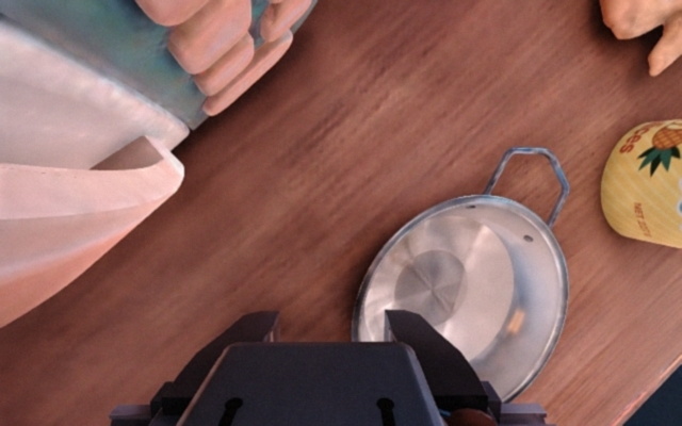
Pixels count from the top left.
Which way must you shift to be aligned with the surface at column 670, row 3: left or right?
Relative to my fingers, the surface at column 670, row 3 is on my right.
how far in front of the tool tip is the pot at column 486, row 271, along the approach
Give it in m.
Along where the gripper points, the separation between its tips and the pot at column 486, row 271 is 0.048 metres.
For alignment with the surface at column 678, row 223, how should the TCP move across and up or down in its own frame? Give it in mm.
To line the gripper up with the surface at column 678, row 223 in its own frame, it should move 154 millimetres right and 34 millimetres up.
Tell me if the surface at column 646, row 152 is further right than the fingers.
Yes
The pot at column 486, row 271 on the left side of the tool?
No
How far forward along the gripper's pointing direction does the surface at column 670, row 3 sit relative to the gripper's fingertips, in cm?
The remaining forward travel before the fingers are even with the surface at column 670, row 3 is 5.3 centimetres.
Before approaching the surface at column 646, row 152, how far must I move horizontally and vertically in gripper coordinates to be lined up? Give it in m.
To center the surface at column 646, row 152 on the tool axis, the gripper moves 0.150 metres right and 0.065 metres up.
